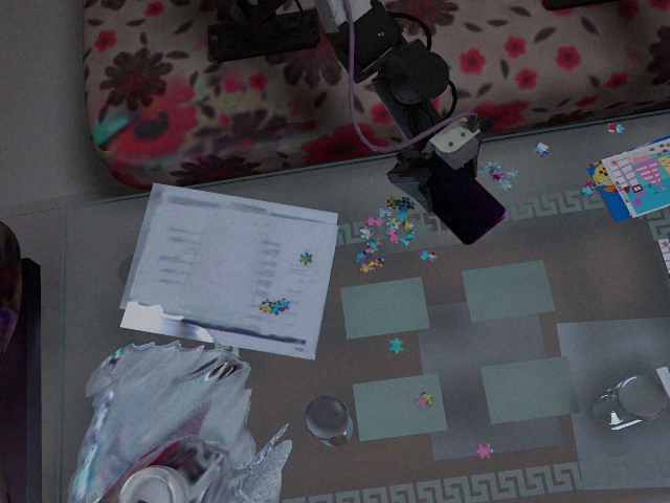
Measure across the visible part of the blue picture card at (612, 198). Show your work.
Real span ≈ 10.1 cm
Opposite edges: (593, 163), (624, 219)
Span in the image = √((624 − 593)² + (219 − 163)²) = 64 px
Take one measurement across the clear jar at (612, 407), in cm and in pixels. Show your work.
Real span ≈ 5.0 cm
Opposite edges: (604, 391), (623, 427)
Span in the image = √((623 − 604)² + (427 − 391)²) = 41 px
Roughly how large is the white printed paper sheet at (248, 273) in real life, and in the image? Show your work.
Real span ≈ 31.3 cm
Opposite edges: (134, 254), (327, 287)
Span in the image = √((327 − 134)² + (287 − 254)²) = 196 px
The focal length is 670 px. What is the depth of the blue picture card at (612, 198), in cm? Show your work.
Distance from the camera = focal length × real span / span in the image = 670 × 10.1 / 64 = 105.7 cm
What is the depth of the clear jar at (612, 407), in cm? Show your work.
Distance from the camera = focal length × real span / span in the image = 670 × 5.0 / 41 = 81.7 cm
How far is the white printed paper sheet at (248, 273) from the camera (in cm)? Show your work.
Distance from the camera = focal length × real span / span in the image = 670 × 31.3 / 196 = 107.0 cm
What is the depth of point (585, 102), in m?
1.251
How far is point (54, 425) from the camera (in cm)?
140.8
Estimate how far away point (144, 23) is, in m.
1.257
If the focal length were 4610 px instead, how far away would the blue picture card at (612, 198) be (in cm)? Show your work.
Distance from the camera = focal length × real span / span in the image = 4610 × 10.1 / 64 = 727.5 cm
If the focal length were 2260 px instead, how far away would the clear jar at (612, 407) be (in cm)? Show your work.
Distance from the camera = focal length × real span / span in the image = 2260 × 5.0 / 41 = 275.6 cm
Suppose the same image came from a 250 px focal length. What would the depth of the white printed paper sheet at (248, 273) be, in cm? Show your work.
Distance from the camera = focal length × real span / span in the image = 250 × 31.3 / 196 = 39.9 cm
